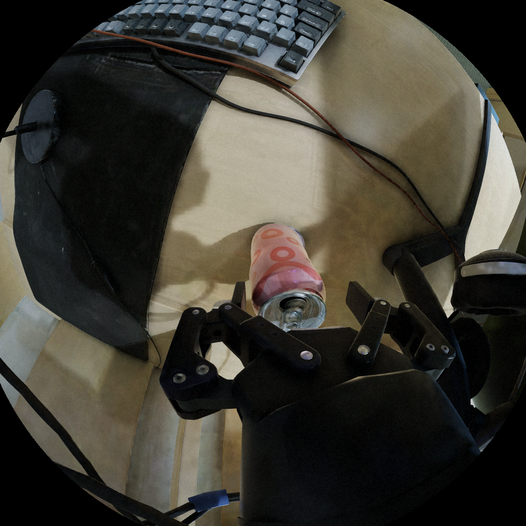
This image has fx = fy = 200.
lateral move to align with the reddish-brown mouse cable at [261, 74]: 3.0 cm to the left
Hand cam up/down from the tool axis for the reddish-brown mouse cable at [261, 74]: up
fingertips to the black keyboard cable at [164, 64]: 26.4 cm
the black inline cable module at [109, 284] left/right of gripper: left
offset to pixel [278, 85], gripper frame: 1.4 cm to the left, 19.3 cm up and 3.5 cm forward
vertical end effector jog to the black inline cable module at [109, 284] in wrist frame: 3.5 cm down
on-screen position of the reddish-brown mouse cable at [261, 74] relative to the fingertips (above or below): above
